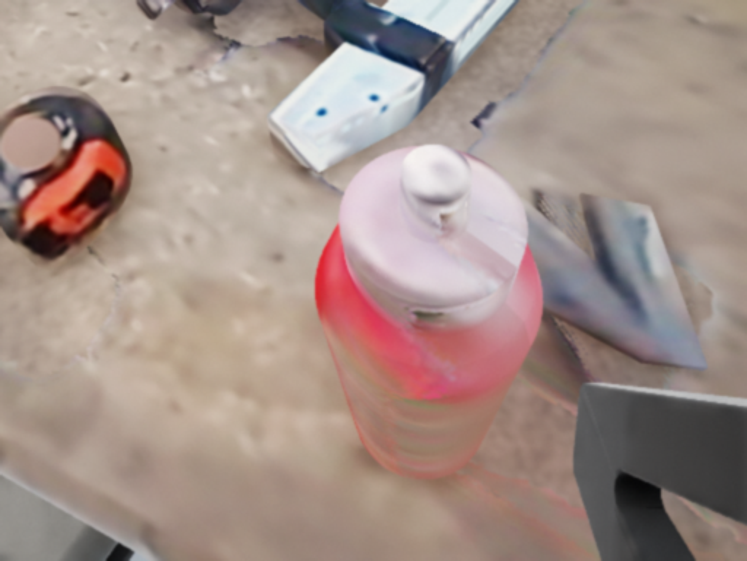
### What planar nudge makes the fingers point straight at the tape measure? Give it in mm.
Left by 129 mm, up by 13 mm

### How far are the tips of the gripper jaws from the red bottle at (439,408)? Give it in mm.
77 mm

### Shift needed to aim at the spot at (59,161), excluding any forward motion? Give it in mm.
Left by 142 mm, up by 24 mm

### camera image wise should i go up or down to be aiming at the spot at (403,195)
Up

